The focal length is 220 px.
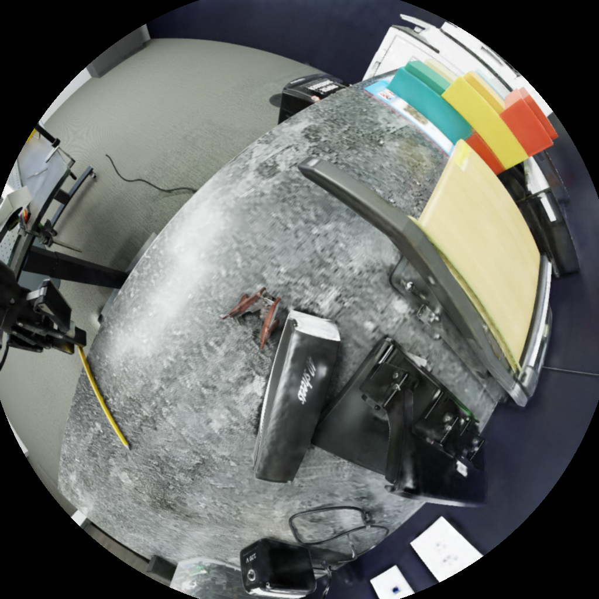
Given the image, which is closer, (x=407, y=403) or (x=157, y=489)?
(x=407, y=403)

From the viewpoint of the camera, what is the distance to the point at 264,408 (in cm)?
17.5

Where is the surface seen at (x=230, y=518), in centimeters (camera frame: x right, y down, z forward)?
(-10.2, 32.5, 19.3)

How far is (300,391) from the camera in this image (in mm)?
152

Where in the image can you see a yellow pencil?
(103,403)

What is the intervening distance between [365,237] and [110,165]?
1866mm

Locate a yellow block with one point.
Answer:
(475, 126)

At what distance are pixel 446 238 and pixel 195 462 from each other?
0.402m

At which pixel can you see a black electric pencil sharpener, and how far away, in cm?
[262, 543], 18.1 cm

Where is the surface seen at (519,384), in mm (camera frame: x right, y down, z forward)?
(349, 135, 199)

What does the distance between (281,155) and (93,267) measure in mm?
889

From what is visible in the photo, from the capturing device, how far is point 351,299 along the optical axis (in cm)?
23.4

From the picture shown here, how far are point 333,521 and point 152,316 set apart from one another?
39.9 cm

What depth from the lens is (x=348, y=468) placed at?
0.224m

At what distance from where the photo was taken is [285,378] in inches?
6.01

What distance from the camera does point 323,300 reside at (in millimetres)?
229

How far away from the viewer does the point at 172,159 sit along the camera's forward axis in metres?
1.027

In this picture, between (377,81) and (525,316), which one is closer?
(525,316)

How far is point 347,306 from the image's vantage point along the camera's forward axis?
9.17 inches

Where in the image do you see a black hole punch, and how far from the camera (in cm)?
(425,417), 21.6 cm

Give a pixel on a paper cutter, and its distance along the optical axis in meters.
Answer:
[448, 251], 0.201 meters

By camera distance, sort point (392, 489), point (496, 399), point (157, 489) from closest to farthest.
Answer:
point (392, 489) < point (157, 489) < point (496, 399)
